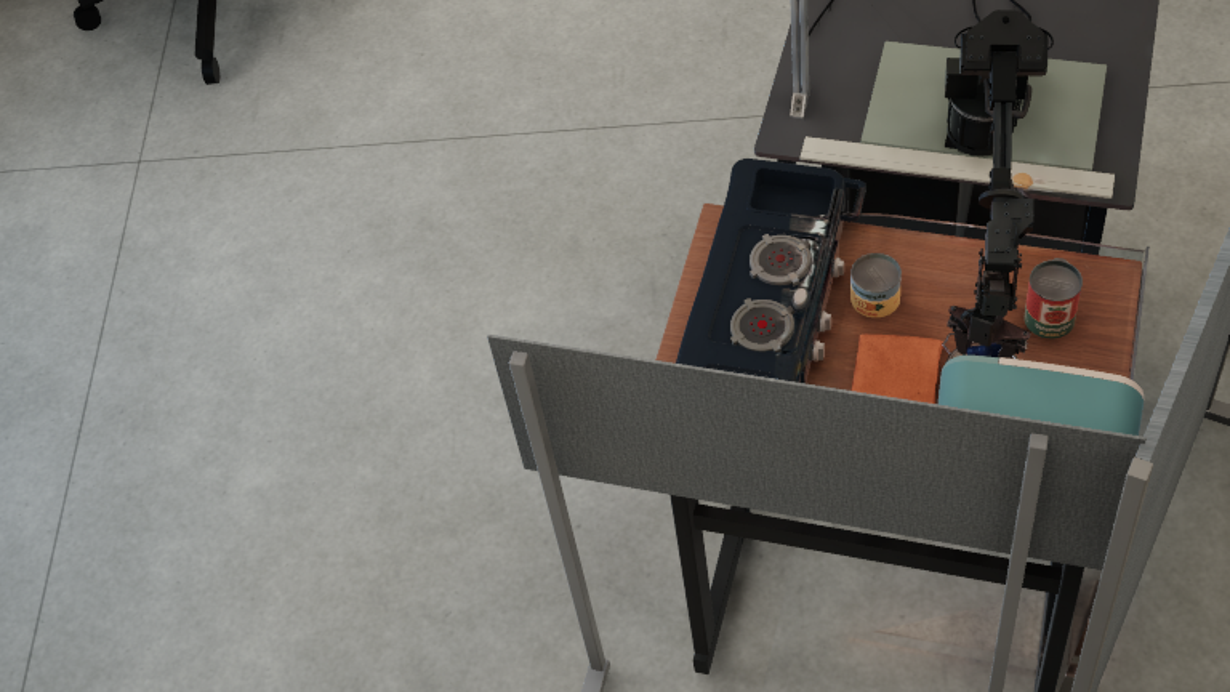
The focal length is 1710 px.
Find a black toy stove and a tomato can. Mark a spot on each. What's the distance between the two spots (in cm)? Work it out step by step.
Black toy stove: pixel (771, 308), depth: about 221.3 cm
Tomato can: pixel (1054, 297), depth: about 214.0 cm
Offset in the image plane: about 34.9 cm
Depth offset = 221.3 - 214.0 = 7.3 cm
Total distance = sqrt(offset in the image plane^2 + depth offset^2) = sqrt(34.9^2 + 7.3^2) = 35.7 cm
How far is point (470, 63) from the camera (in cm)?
357.9
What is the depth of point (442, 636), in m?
2.80
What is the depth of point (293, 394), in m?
3.12
